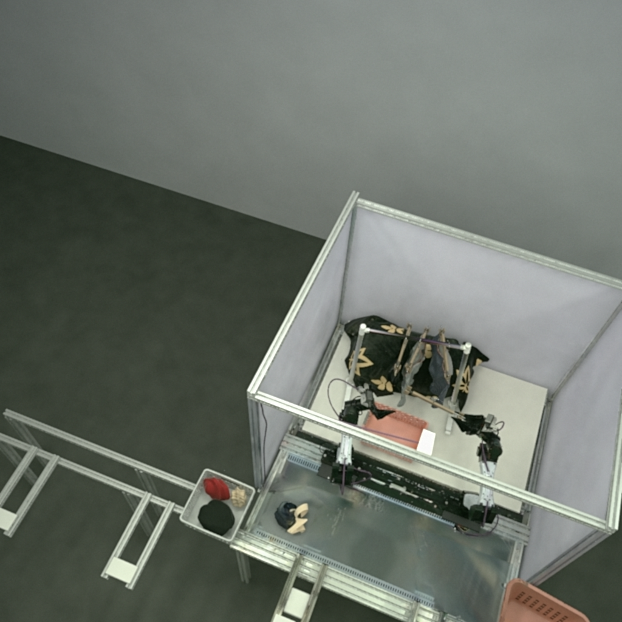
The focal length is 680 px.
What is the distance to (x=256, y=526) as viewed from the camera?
10.190ft

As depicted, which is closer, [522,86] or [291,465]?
[291,465]

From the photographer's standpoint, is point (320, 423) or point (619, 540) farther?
point (619, 540)

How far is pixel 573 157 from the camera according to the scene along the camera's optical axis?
3.717m

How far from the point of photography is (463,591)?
2985 millimetres

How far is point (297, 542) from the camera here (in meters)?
3.072

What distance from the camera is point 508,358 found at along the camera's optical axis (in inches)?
137.49

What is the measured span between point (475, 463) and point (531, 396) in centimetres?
50.7

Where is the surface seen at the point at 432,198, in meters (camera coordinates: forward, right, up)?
(4.338, 0.778, 0.720)

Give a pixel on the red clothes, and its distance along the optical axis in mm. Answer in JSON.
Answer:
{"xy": [212, 488], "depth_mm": 3066}

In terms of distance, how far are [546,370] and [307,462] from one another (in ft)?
4.254

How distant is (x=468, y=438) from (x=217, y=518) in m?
1.289

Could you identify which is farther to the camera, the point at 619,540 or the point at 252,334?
the point at 252,334

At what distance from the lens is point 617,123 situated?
11.366ft

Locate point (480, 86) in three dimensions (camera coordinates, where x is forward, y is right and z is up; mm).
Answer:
(3586, 896, 1185)

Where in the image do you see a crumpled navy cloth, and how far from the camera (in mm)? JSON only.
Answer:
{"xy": [290, 519], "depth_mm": 3077}

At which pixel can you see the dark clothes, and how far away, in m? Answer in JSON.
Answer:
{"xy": [223, 519], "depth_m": 3.010}

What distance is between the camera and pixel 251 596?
3652 millimetres

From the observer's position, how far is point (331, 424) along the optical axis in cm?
236.2

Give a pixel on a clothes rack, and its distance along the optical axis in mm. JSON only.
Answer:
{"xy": [375, 331], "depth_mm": 3078}

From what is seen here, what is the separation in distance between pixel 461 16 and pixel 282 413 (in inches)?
83.09
